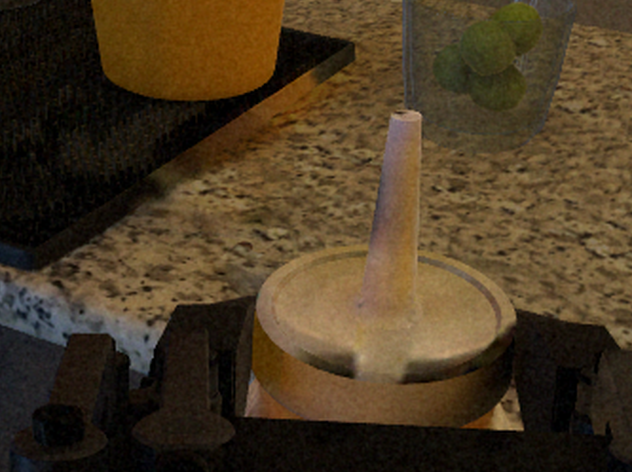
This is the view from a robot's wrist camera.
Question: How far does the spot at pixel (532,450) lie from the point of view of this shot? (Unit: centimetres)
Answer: About 13.7 centimeters.

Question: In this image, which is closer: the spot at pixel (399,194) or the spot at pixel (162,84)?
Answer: The spot at pixel (399,194).

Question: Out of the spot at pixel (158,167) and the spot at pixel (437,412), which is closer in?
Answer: The spot at pixel (437,412).

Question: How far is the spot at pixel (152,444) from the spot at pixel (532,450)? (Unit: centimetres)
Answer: About 4.7 centimeters.

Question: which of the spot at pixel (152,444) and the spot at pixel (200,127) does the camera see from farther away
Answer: The spot at pixel (200,127).

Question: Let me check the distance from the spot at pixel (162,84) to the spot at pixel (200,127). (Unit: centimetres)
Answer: About 2.9 centimeters.

